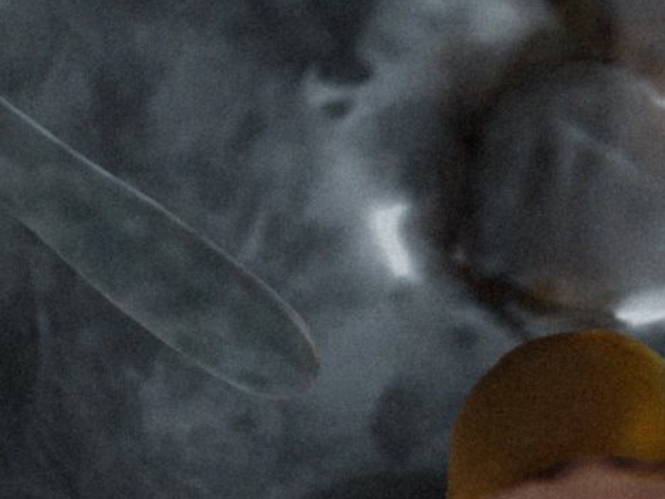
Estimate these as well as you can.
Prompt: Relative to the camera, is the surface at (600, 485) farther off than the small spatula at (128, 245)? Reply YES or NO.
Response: NO

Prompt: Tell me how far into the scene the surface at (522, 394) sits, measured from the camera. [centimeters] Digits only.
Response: 8.7

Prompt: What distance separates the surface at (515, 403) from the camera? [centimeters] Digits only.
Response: 8.7

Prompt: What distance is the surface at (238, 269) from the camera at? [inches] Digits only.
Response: 4.2

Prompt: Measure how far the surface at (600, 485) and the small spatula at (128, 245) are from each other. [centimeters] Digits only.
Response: 7.6

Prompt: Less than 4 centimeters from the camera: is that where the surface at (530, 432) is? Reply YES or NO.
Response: NO

